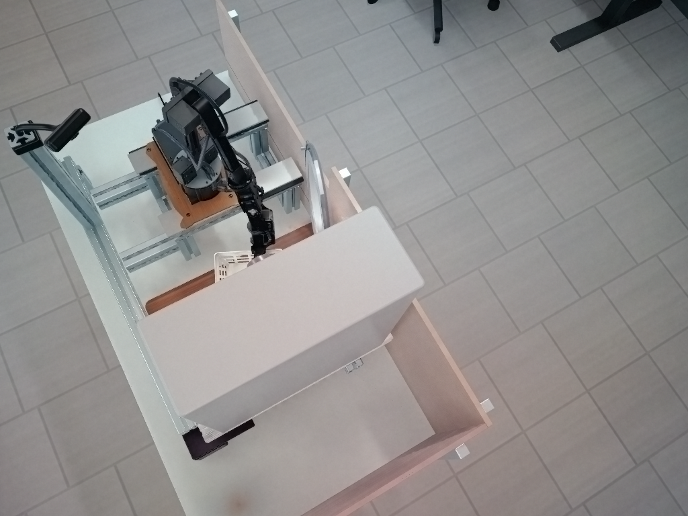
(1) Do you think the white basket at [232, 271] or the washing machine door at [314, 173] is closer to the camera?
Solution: washing machine door
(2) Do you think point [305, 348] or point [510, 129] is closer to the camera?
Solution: point [305, 348]
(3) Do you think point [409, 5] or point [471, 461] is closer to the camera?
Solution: point [471, 461]
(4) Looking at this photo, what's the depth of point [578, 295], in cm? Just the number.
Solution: 228
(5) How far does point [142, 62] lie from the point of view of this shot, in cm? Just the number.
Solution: 249
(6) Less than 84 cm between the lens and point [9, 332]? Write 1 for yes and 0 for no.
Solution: 0
